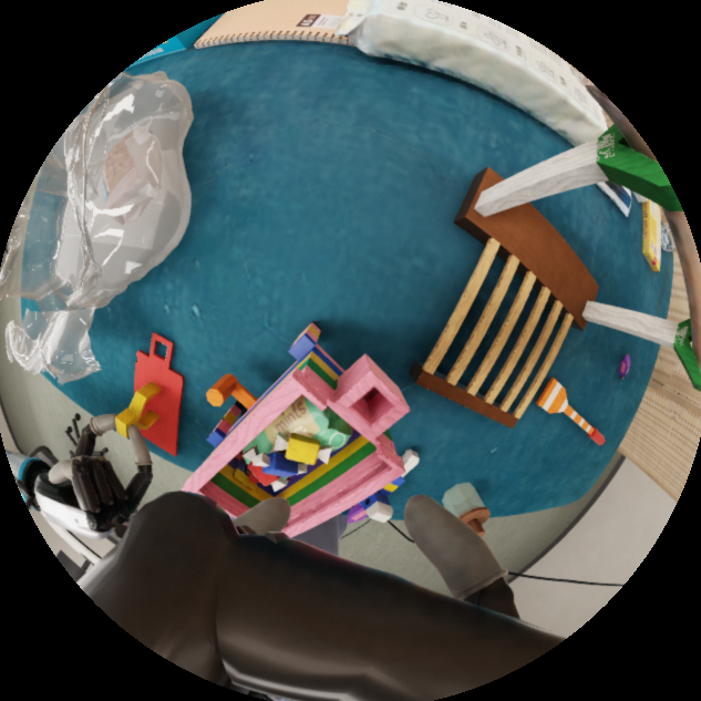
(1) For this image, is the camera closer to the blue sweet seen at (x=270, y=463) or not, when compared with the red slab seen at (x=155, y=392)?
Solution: yep
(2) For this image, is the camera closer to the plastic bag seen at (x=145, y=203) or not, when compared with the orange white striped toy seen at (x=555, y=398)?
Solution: yep
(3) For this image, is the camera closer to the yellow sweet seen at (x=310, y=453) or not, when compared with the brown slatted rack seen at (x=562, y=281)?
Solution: yep
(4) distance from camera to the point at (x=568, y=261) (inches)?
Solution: 6.9 inches
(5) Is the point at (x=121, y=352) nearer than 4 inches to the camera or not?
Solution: nope
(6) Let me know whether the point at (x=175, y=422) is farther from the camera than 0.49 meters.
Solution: nope
